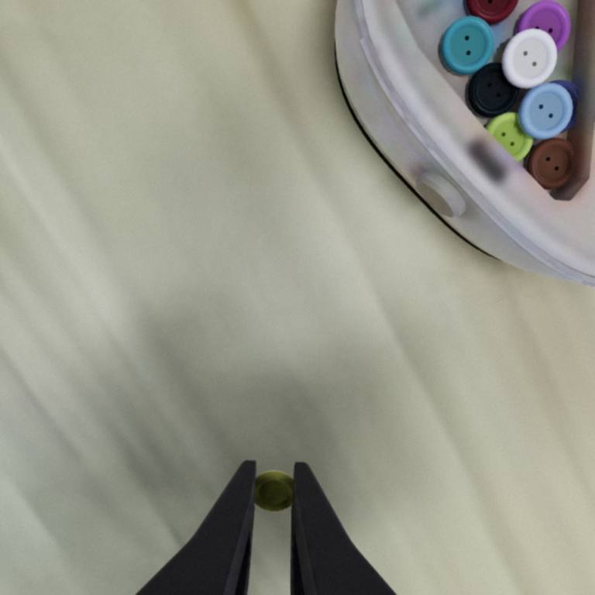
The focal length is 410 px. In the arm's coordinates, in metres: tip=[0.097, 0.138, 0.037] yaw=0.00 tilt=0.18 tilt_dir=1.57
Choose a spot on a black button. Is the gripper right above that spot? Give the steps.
Black button: pixel (490, 78)
Going straight down, the gripper lands at: (277, 414)
Offset right in the image: about 0.043 m
Offset up in the image: about 0.097 m
Image right, in the arm's axes = (cos(yaw), sin(yaw)) = (cos(0.00), sin(0.00)) = (1.000, 0.000)
Image up, in the arm's axes = (-sin(yaw), cos(yaw)) = (0.000, 1.000)
Move = offset right * image right + offset up * image up = 0.043 * (1.000, 0.000) + 0.097 * (0.000, 1.000) = (0.043, 0.097) m
New position = tip + move = (0.097, 0.138) + (0.043, 0.097) = (0.140, 0.235) m
Length of the move = sqrt(0.043^2 + 0.097^2) = 0.106 m
Lined up (within 0.02 m)? 0.106 >= 0.02, so no
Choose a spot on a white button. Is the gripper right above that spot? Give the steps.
White button: pixel (523, 56)
Going straight down, the gripper lands at: (277, 414)
Offset right in the image: about 0.048 m
Offset up in the image: about 0.101 m
Image right, in the arm's axes = (cos(yaw), sin(yaw)) = (cos(0.00), sin(0.00)) = (1.000, 0.000)
Image up, in the arm's axes = (-sin(yaw), cos(yaw)) = (0.000, 1.000)
Move = offset right * image right + offset up * image up = 0.048 * (1.000, 0.000) + 0.101 * (0.000, 1.000) = (0.048, 0.101) m
New position = tip + move = (0.097, 0.138) + (0.048, 0.101) = (0.145, 0.239) m
Length of the move = sqrt(0.048^2 + 0.101^2) = 0.112 m
Lined up (within 0.02 m)? 0.112 >= 0.02, so no
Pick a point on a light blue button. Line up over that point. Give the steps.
Light blue button: pixel (551, 116)
Going straight down, the gripper lands at: (277, 414)
Offset right in the image: about 0.057 m
Offset up in the image: about 0.090 m
Image right, in the arm's axes = (cos(yaw), sin(yaw)) = (cos(0.00), sin(0.00)) = (1.000, 0.000)
Image up, in the arm's axes = (-sin(yaw), cos(yaw)) = (0.000, 1.000)
Move = offset right * image right + offset up * image up = 0.057 * (1.000, 0.000) + 0.090 * (0.000, 1.000) = (0.057, 0.090) m
New position = tip + move = (0.097, 0.138) + (0.057, 0.090) = (0.154, 0.228) m
Length of the move = sqrt(0.057^2 + 0.090^2) = 0.107 m
Lined up already (within 0.02 m)? 0.107 >= 0.02, so no
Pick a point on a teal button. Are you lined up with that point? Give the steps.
Teal button: pixel (477, 39)
Going straight down, the gripper lands at: (277, 414)
Offset right in the image: about 0.039 m
Offset up in the image: about 0.105 m
Image right, in the arm's axes = (cos(yaw), sin(yaw)) = (cos(0.00), sin(0.00)) = (1.000, 0.000)
Image up, in the arm's axes = (-sin(yaw), cos(yaw)) = (0.000, 1.000)
Move = offset right * image right + offset up * image up = 0.039 * (1.000, 0.000) + 0.105 * (0.000, 1.000) = (0.039, 0.105) m
New position = tip + move = (0.097, 0.138) + (0.039, 0.105) = (0.136, 0.243) m
Length of the move = sqrt(0.039^2 + 0.105^2) = 0.112 m
Lined up (within 0.02 m)? 0.112 >= 0.02, so no
